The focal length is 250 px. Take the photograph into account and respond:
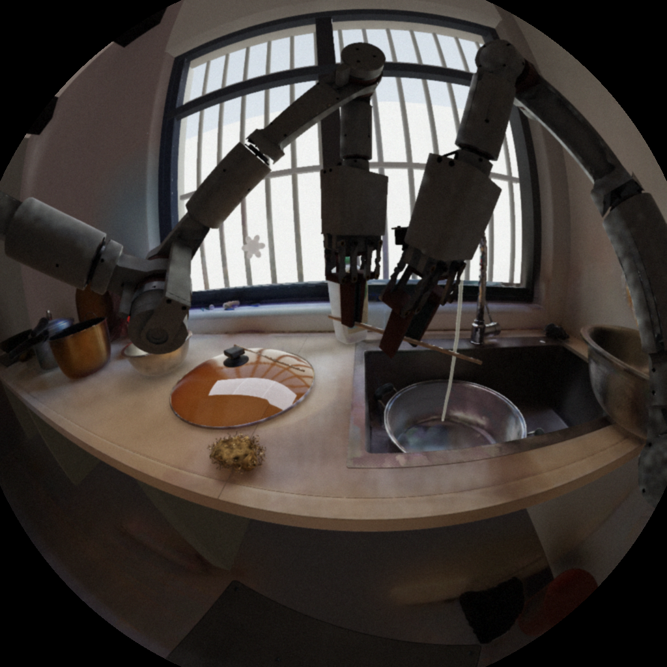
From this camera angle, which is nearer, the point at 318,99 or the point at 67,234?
the point at 67,234

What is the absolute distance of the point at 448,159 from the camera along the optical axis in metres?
0.141

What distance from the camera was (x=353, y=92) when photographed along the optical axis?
0.186 metres

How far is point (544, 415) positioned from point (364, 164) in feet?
2.654

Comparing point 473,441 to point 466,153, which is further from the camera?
point 473,441

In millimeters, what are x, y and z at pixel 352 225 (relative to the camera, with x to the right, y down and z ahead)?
(21, -123, 270)

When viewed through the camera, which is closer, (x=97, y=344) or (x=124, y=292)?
(x=124, y=292)

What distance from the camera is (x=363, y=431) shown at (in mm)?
345

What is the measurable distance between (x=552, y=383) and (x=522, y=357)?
0.595ft

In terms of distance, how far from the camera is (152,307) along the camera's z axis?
0.627 feet

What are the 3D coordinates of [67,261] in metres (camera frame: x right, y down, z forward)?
(-0.253, -0.068, 0.136)

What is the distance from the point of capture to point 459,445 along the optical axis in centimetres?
52.2

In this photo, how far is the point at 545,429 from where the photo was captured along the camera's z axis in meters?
0.496

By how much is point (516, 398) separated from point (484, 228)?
2.170ft

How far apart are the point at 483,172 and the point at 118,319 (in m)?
1.203

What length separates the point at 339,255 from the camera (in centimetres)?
28.2

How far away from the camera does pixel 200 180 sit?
0.845m
